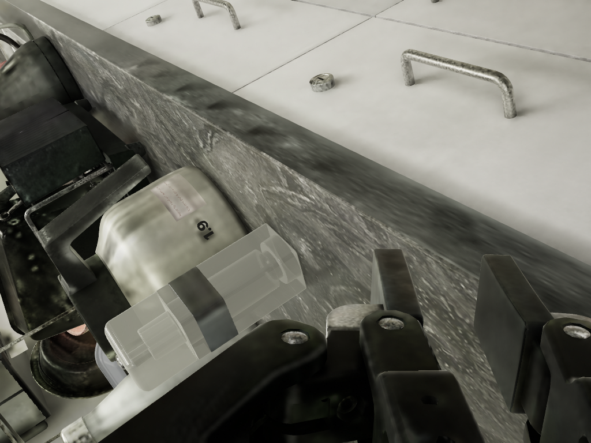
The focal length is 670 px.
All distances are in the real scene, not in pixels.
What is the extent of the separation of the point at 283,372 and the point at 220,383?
11 millimetres

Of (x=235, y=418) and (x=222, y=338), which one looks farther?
(x=222, y=338)

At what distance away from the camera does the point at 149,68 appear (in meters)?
0.690

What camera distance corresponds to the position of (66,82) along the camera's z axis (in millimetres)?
1037

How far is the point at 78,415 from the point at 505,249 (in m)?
1.064

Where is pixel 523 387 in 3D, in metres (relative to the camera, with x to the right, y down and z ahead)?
(0.047, 0.034, 0.137)

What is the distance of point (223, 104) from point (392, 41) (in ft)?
0.518

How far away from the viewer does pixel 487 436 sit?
0.394 metres

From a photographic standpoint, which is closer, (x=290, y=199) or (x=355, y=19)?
(x=290, y=199)

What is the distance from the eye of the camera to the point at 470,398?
0.386 metres

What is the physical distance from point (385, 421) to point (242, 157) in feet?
1.392

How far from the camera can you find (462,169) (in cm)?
39.8

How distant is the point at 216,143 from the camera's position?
554 millimetres

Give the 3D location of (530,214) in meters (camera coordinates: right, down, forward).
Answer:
(0.122, -0.004, 0.348)

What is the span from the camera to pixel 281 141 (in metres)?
0.475

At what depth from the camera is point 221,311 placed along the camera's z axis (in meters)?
0.506

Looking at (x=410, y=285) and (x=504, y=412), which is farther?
(x=504, y=412)
